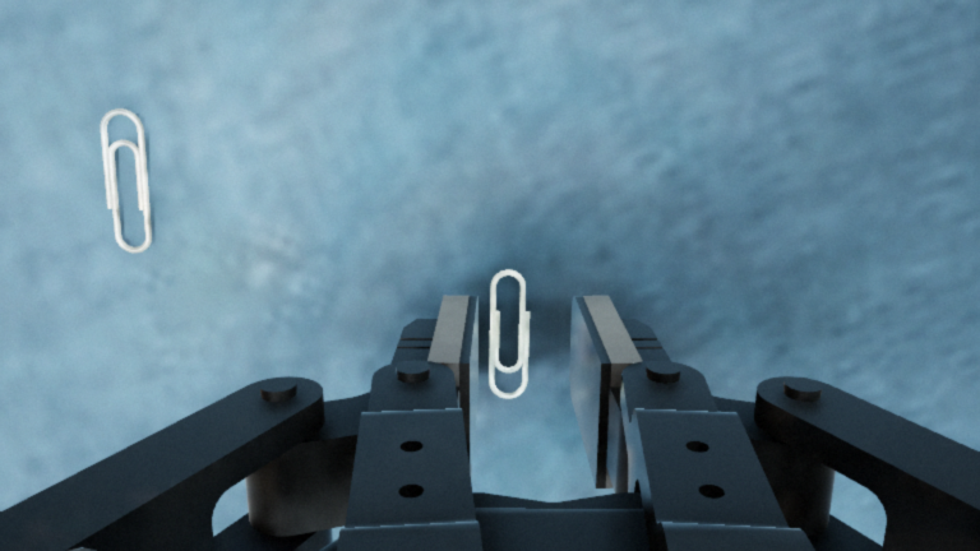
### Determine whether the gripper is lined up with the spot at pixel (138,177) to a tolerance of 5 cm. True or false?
false

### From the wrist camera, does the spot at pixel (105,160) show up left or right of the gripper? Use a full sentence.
The spot at pixel (105,160) is positioned to the gripper's left.

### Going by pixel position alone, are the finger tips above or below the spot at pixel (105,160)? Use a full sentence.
In the image, the finger tips are below the spot at pixel (105,160).

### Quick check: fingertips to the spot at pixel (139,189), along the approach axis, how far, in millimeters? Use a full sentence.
Counting only the direction the gripper points, the spot at pixel (139,189) is ahead of the jaw tips by 11 mm.

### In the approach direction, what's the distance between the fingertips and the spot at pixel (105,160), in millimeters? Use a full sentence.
The fingertips would draw even with the spot at pixel (105,160) after a forward move of 11 mm.

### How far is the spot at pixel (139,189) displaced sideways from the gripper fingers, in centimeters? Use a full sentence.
The lateral move that lines the hand up with the spot at pixel (139,189) is 7.6 cm to the left.

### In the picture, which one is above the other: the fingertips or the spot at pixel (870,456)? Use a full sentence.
In the picture, the fingertips are above the spot at pixel (870,456).

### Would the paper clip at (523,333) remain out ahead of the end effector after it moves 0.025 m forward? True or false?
false

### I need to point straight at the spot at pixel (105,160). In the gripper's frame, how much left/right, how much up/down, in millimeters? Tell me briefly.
Move 82 mm to the left and 36 mm up.

